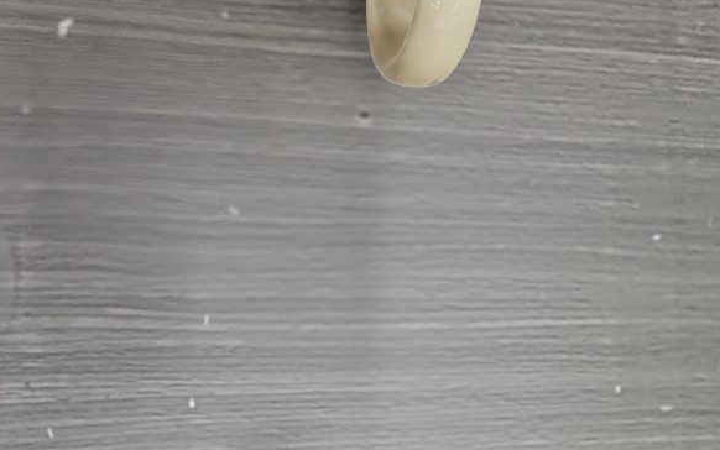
Which is further off, the surface at (589, 390) or the surface at (16, 420)?
A. the surface at (16, 420) B. the surface at (589, 390)
B
depth of the surface at (353, 158)
A. 188 millimeters B. 266 millimeters C. 375 millimeters
B
From the camera, how far is the surface at (81, 351)?
A. 504 millimeters B. 1029 millimeters C. 247 millimeters
C
